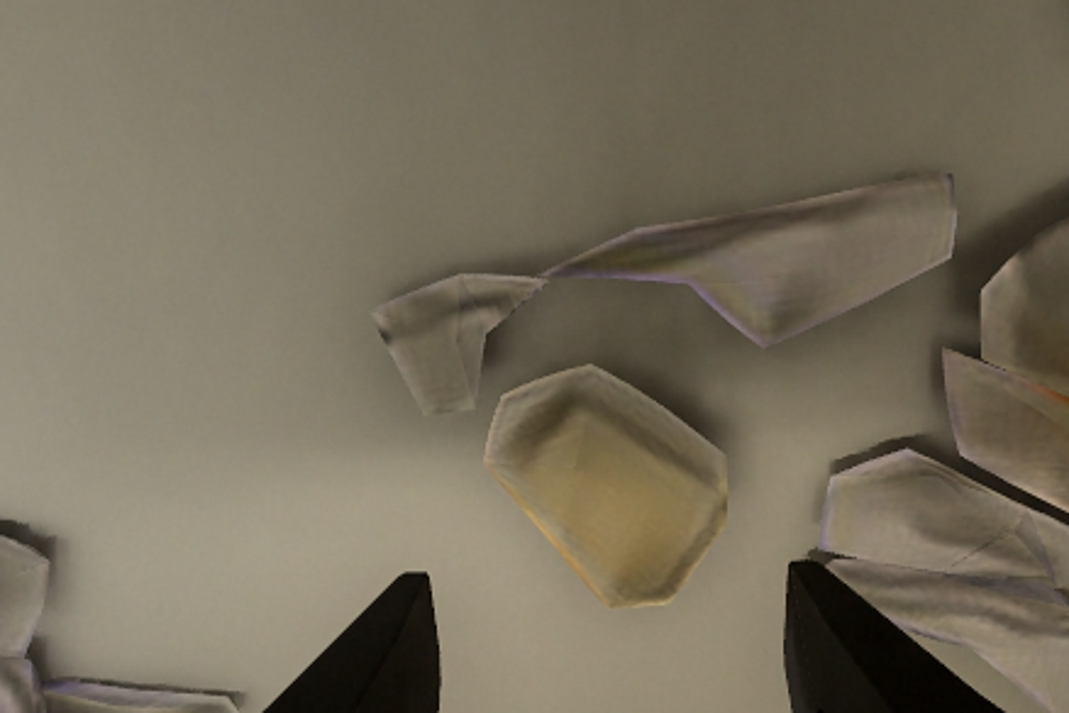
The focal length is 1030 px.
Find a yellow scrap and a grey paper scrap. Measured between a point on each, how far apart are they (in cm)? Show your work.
Yellow scrap: pixel (555, 462), depth ~ 12.8 cm
Grey paper scrap: pixel (438, 352), depth ~ 12.2 cm
Offset across the image ~ 2.0 cm
Depth offset = 12.8 - 12.2 = 0.6 cm
Distance = sqrt(offset across the image**2 + depth offset**2) = sqrt(2.0**2 + 0.6**2) = 2.1 cm
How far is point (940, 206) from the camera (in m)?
0.114
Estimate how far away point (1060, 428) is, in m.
0.118
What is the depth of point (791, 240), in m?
0.117
